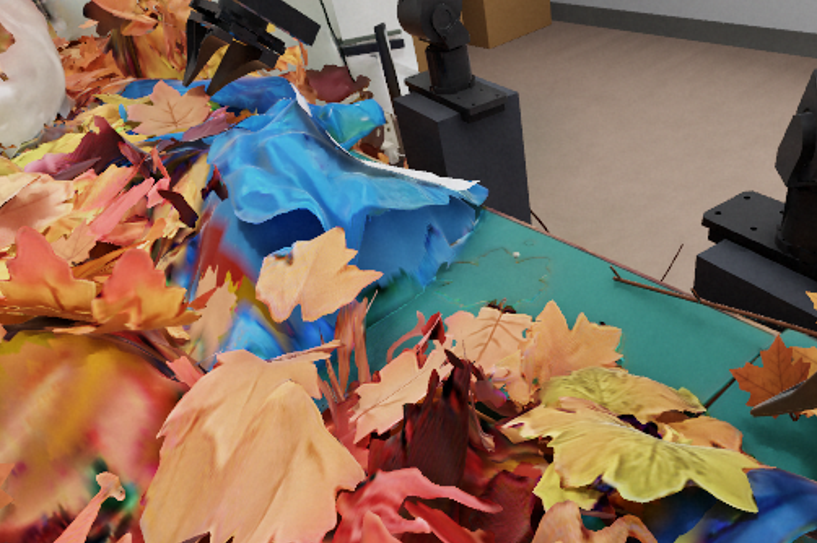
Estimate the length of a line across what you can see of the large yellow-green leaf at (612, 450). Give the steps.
True size ≈ 13.4 cm
Edge pixels: (498, 430), (745, 473)
Size in the image = sqrt((745 - 498)^2 + (473 - 430)^2) = 251 px
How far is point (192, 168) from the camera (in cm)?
58.4
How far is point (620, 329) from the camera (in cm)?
50.2
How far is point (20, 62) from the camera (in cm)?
77.7
